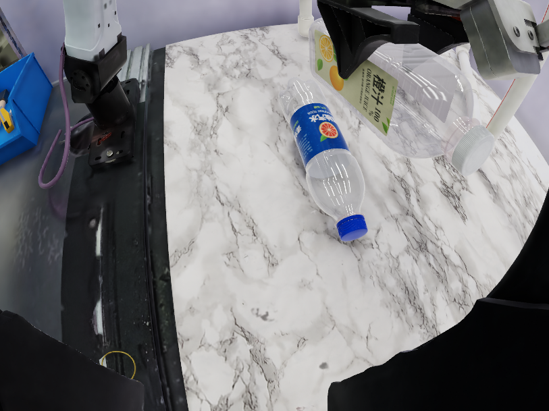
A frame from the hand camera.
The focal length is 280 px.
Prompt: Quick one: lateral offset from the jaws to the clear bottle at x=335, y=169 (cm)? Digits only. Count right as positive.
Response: +9.9

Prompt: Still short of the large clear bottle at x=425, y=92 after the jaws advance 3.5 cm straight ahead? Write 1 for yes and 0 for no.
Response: 1

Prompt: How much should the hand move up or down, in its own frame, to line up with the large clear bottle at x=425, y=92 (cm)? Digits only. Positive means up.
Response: +13.5

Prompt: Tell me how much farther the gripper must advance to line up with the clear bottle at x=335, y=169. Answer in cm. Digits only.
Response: 19.7

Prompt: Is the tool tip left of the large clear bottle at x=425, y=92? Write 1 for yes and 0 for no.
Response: 1

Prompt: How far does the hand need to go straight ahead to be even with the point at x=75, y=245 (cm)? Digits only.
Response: 25.0

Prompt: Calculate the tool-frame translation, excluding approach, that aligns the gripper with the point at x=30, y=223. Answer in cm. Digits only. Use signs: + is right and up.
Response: [-32.4, +3.1]

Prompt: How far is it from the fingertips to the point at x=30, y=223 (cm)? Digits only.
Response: 42.9

